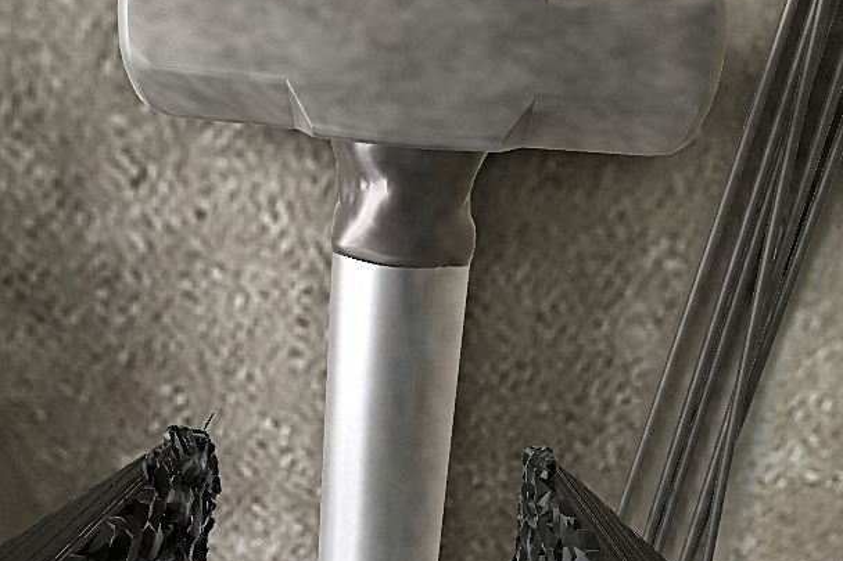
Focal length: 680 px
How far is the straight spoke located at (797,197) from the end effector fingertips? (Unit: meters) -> 0.091 meters.
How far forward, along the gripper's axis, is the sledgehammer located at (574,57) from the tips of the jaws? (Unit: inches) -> 0.8 inches.
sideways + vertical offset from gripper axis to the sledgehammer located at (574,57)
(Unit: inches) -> 1.1 inches right / 2.2 inches up.
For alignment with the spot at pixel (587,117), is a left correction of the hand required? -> Nope.
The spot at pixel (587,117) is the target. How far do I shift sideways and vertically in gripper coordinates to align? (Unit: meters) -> 0.031 meters right / 0.047 meters up.
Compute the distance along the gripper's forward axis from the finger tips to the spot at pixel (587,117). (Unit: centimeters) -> 2.2 centimeters.
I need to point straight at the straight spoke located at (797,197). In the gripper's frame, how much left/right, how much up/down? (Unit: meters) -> 0.075 meters right / 0.028 meters up.
